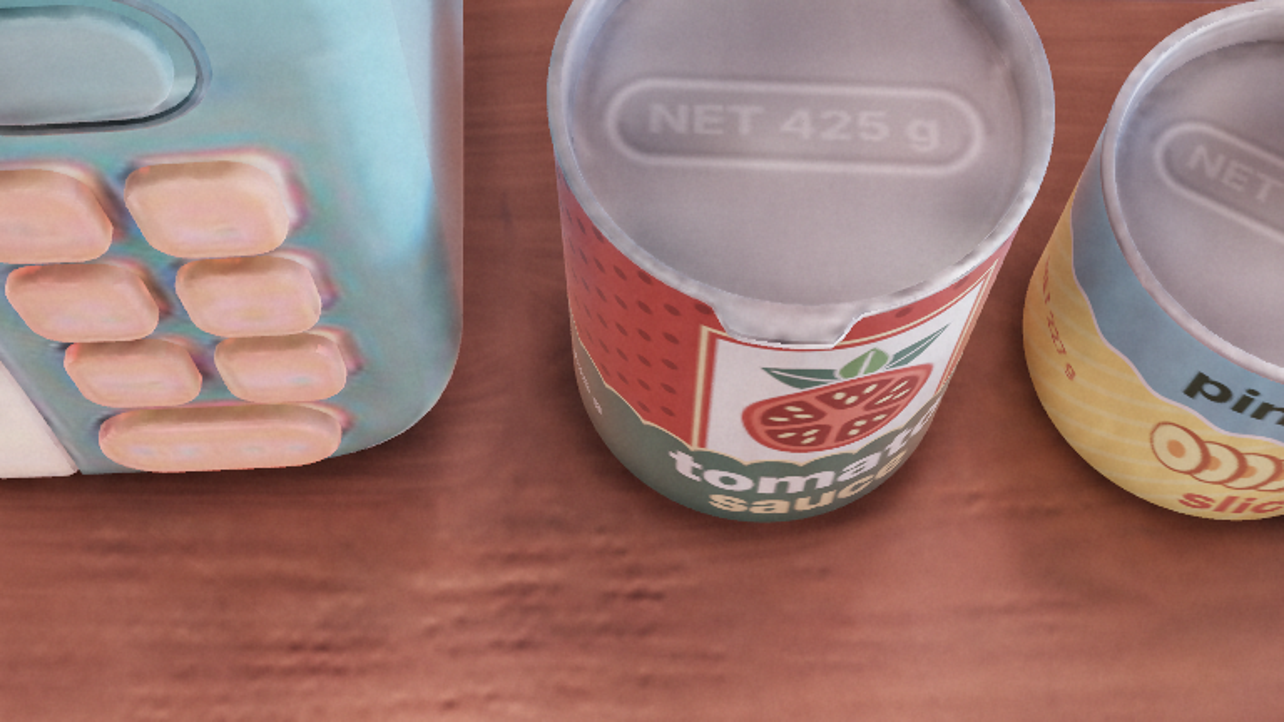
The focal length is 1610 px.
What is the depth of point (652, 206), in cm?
21.0
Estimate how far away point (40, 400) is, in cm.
24.1
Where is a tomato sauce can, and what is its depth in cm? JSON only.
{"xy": [699, 141], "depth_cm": 21.4}
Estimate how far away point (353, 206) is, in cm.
19.5
